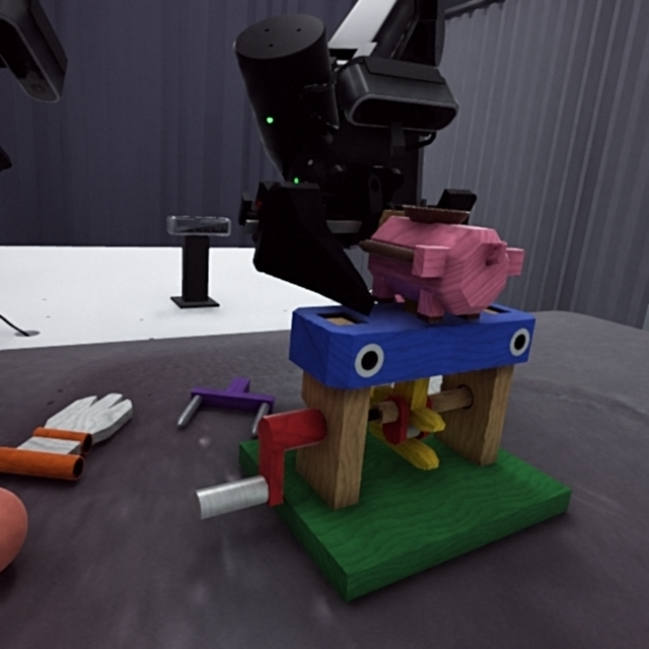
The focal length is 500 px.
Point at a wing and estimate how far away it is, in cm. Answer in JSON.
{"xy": [67, 444], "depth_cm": 32.0}
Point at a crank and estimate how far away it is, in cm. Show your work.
Location: (253, 489)
Edge pixels: (222, 514), (318, 409)
Apparent span = √((318 − 222)² + (514 − 409)²) = 142 px
Real span ≈ 7.1 cm
Depth = focal length × real span ÷ apparent span = 500 × 7.1 ÷ 142 = 25.0 cm
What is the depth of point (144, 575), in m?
0.237
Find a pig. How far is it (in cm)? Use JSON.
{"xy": [447, 270], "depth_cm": 24.6}
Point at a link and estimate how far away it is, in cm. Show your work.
Location: (236, 399)
Edge pixels: (190, 400), (273, 409)
Apparent span = √((273 − 190)² + (409 − 400)²) = 83 px
Real span ≈ 6.7 cm
Depth = focal length × real span ÷ apparent span = 500 × 6.7 ÷ 83 = 40.4 cm
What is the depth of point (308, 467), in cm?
29.1
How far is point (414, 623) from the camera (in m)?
0.223
